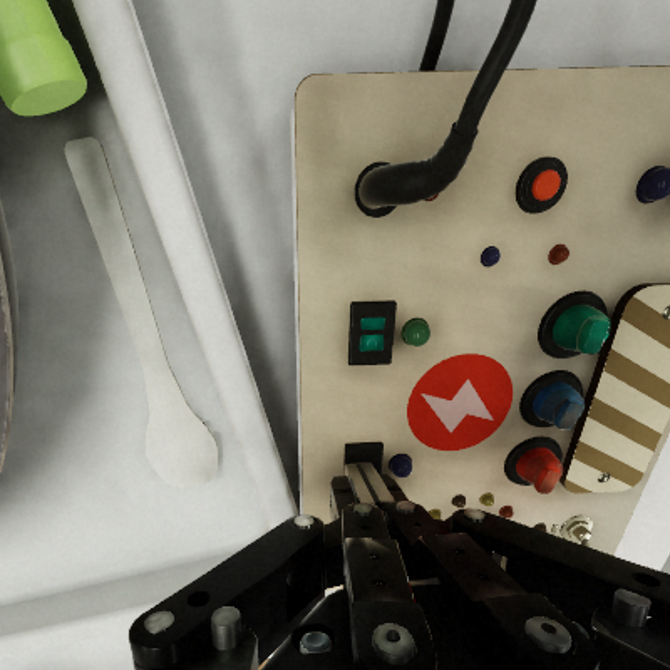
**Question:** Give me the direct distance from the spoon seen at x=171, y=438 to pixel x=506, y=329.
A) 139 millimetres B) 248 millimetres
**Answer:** A

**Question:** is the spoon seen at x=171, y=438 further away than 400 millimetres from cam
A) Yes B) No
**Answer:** B

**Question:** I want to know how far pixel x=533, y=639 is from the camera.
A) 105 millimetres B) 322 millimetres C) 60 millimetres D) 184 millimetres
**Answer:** C

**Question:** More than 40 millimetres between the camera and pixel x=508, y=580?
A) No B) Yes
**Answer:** B

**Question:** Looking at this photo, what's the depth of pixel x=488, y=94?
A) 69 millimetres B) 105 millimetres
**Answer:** B

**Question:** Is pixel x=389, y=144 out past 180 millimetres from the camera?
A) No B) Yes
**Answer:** A

